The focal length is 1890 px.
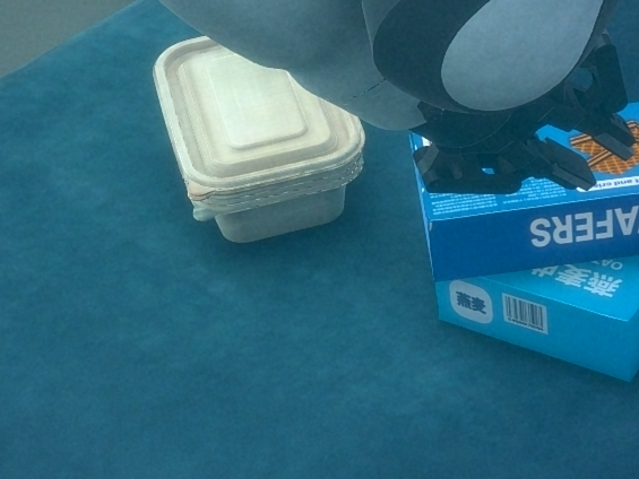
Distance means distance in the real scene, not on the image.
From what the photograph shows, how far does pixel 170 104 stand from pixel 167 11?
238 mm

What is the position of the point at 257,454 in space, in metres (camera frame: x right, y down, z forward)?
(-0.038, 0.131, 1.146)

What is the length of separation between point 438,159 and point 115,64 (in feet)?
1.701

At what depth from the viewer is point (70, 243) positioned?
1.317 m

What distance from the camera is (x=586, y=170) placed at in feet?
3.504

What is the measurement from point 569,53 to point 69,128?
2.329ft

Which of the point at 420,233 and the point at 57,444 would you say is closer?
the point at 57,444

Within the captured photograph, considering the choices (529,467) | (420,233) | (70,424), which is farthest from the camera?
(420,233)

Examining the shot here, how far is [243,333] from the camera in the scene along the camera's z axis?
4.026ft

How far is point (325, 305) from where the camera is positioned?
1.238 meters

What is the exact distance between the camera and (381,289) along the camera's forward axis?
1243 millimetres

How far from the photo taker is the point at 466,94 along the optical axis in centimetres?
77.2

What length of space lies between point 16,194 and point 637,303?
1.566 ft

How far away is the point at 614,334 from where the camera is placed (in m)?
1.132

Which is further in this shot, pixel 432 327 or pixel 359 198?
pixel 359 198

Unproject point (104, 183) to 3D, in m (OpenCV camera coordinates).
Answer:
(-0.155, -0.040, 1.364)

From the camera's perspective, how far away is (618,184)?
1.138 metres
